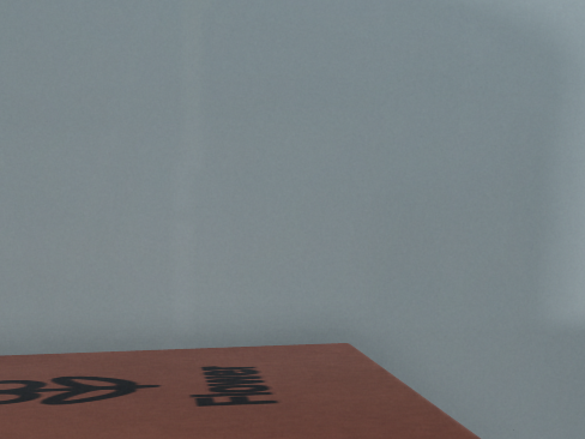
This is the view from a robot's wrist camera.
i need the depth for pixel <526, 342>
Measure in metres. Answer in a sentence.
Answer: The depth is 0.148 m.
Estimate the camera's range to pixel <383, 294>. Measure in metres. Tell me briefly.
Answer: 0.146 m from the camera.
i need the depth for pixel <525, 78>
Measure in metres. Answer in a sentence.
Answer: Pixel <525, 78> sits about 0.147 m away.
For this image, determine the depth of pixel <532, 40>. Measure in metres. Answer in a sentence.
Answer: The camera is 0.147 m from pixel <532, 40>.
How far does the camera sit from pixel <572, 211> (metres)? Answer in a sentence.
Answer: That's 0.148 m.
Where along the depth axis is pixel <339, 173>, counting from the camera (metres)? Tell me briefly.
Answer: Estimated at 0.145 m.
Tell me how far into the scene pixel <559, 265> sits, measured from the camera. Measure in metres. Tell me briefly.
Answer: 0.148 m or so.
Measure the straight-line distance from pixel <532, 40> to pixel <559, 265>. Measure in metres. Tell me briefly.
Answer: About 0.024 m, straight-line.
